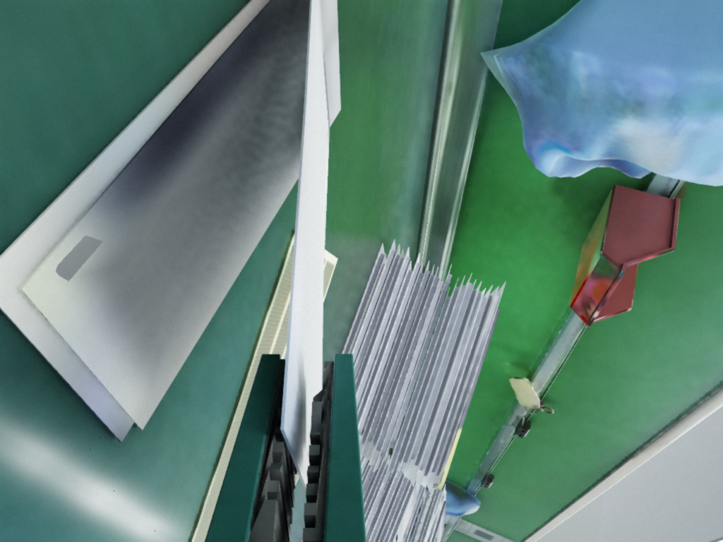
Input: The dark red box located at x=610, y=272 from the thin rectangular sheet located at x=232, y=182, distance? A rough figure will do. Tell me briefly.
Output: Best guess: 45 cm.
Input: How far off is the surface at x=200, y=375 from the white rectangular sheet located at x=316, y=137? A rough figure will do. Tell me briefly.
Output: That's roughly 11 cm.
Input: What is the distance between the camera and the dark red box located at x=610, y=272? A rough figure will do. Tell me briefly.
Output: 55 cm, roughly.
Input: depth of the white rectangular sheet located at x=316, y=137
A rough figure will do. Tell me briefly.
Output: About 20 cm.
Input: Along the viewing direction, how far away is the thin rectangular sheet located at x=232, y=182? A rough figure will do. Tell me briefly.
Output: Roughly 20 cm from the viewpoint.
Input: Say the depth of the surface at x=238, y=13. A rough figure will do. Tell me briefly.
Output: Estimated at 18 cm.
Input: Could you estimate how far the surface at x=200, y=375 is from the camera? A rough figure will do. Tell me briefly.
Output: 23 cm, roughly.
